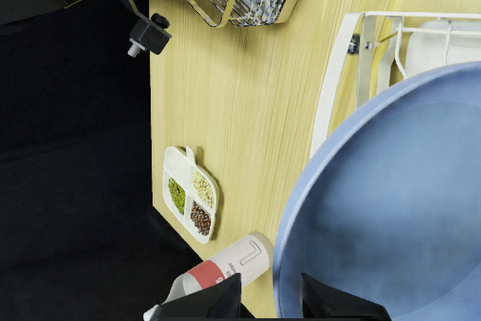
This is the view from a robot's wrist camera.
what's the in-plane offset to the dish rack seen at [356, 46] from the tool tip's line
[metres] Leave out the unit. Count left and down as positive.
(-0.066, -0.135)
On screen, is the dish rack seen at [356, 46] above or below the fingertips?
above
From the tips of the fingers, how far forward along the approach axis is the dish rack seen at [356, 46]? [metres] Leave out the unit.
0.098
